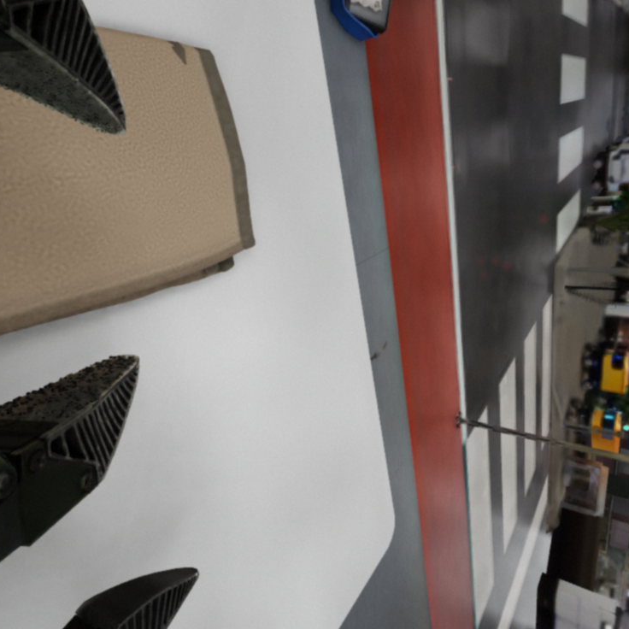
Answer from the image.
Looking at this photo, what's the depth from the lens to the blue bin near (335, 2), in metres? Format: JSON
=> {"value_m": 1.708}
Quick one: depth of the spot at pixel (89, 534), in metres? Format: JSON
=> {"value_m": 0.316}
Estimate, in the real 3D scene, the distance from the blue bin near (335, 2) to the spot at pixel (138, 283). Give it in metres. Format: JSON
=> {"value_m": 1.831}
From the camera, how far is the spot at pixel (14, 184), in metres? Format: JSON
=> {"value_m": 0.236}
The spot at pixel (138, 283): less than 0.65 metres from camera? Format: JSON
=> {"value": true}
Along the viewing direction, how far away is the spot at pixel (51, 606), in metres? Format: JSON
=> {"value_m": 0.300}
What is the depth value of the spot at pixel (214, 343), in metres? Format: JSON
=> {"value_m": 0.390}
